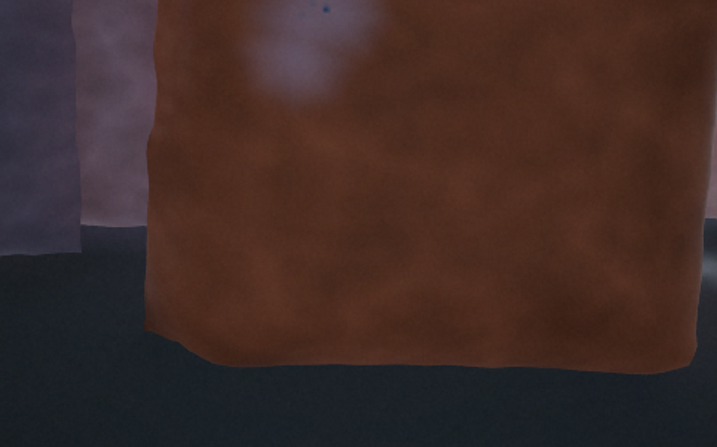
Q1. Can you see whether the spot at (627,69) or the spot at (0,366) is farther from the camera?
A1. the spot at (0,366)

Q2. Can you see whether the spot at (708,110) or the spot at (112,361) is farther from the camera?
A2. the spot at (112,361)

Q3. Can you see whether the spot at (390,374) or the spot at (610,312) is farther from the camera?
A3. the spot at (390,374)

Q4. Estimate the distance that separates the spot at (627,69) and the spot at (112,361).
A4. 4.3 inches

Q5. what depth is the spot at (457,140) at
A5. 4.9 inches

Q6. Can you estimate how far the spot at (708,110) is from the spot at (0,366)?
A6. 5.3 inches

